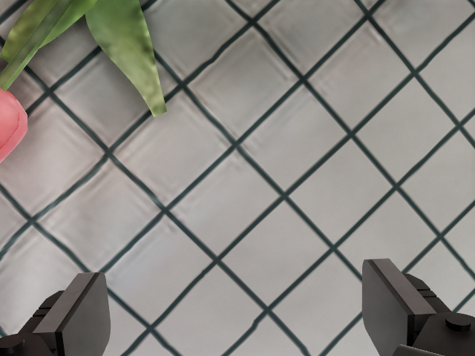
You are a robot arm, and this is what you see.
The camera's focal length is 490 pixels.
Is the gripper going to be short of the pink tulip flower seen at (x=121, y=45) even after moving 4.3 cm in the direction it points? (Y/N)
Y
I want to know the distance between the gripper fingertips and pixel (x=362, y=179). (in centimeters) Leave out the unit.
12.9
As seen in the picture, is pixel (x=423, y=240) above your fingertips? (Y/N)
Y
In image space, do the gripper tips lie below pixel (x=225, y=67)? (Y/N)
Y
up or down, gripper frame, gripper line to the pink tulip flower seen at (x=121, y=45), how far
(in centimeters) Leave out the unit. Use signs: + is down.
-7.8
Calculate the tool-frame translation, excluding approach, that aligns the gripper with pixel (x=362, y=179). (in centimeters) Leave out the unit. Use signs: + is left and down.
-6.7, -1.1
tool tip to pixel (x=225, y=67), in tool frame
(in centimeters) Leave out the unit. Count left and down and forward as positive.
0.4, -6.8, 10.7
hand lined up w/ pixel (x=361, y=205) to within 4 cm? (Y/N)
N
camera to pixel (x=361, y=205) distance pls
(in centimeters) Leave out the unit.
25.7
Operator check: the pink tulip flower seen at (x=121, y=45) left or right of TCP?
left
